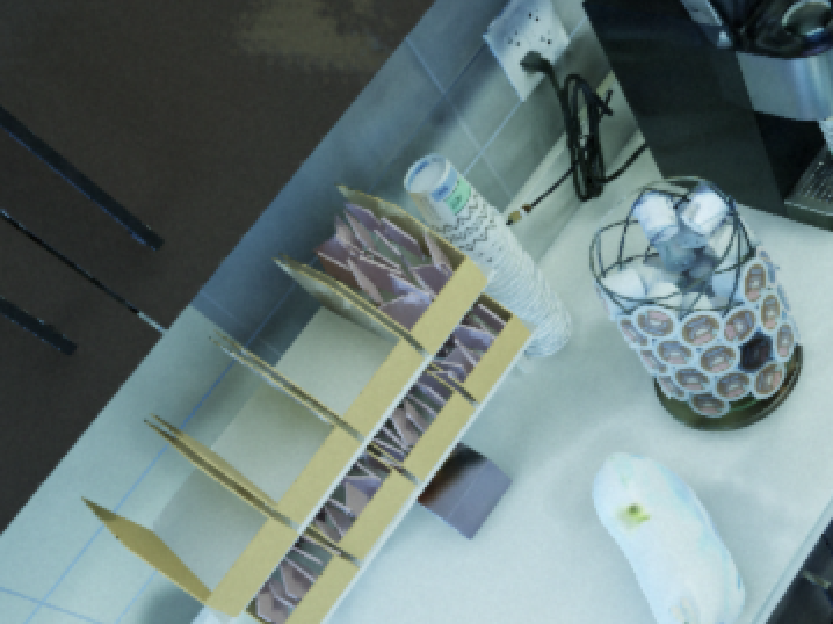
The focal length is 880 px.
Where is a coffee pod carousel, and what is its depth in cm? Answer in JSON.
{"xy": [657, 321], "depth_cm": 92.2}
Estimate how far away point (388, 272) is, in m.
0.994
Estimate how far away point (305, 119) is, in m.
0.669
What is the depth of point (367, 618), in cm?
121.4
